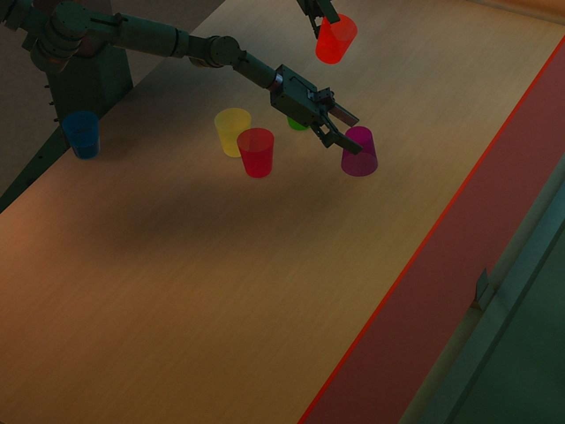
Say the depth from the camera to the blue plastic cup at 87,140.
2.43 m.
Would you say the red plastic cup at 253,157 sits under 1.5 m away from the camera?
No.
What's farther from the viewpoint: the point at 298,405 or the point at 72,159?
The point at 72,159.
